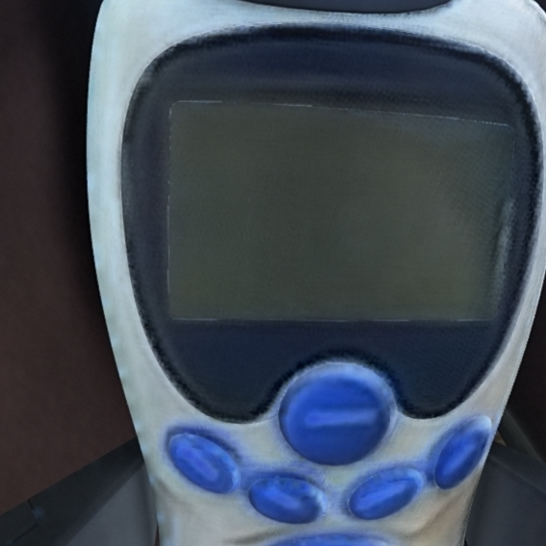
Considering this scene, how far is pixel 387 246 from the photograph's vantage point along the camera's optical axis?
0.08 metres

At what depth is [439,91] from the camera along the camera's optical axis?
0.07 meters

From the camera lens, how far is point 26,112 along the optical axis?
244 mm

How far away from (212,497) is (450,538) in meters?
0.04

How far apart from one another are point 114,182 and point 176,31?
21 millimetres

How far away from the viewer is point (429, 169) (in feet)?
0.24

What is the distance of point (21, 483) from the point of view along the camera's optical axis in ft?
0.84

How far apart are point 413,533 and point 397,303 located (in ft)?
0.13

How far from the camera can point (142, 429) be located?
8.4 centimetres

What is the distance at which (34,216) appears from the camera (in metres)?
0.25

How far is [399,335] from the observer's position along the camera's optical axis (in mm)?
79

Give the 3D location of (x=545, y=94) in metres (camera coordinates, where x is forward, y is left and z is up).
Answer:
(0.074, -0.036, 0.025)

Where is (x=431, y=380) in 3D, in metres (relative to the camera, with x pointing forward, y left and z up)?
(0.081, -0.022, -0.015)

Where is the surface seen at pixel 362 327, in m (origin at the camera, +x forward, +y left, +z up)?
(0.079, -0.012, -0.007)

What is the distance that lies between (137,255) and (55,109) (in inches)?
8.14

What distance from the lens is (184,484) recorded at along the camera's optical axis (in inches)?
3.34
